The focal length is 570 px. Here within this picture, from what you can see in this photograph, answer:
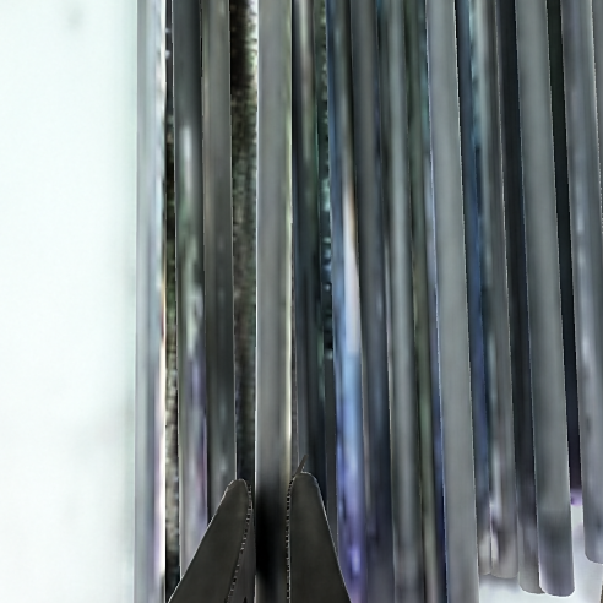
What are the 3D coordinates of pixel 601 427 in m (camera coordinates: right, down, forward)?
(0.067, 0.028, 0.126)

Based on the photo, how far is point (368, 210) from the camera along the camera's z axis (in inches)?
5.52

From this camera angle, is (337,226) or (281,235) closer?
(281,235)

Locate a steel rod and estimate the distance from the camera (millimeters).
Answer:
[267,419], 110 millimeters

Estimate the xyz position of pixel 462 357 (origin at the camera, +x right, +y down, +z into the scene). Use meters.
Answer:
(0.037, 0.013, 0.129)

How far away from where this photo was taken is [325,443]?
0.440 feet

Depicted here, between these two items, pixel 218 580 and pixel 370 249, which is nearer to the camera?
pixel 218 580

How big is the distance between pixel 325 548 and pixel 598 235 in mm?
96

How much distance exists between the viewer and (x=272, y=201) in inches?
4.52

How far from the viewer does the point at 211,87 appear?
5.68 inches

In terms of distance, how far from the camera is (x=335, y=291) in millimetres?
138

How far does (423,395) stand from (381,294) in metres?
0.03

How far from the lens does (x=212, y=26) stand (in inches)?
5.77

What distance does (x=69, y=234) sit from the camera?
0.14 meters

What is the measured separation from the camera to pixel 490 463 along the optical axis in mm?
130

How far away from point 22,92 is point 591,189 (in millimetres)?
142

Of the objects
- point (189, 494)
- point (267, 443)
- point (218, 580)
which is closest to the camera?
point (218, 580)

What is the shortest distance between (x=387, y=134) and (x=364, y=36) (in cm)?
2.6
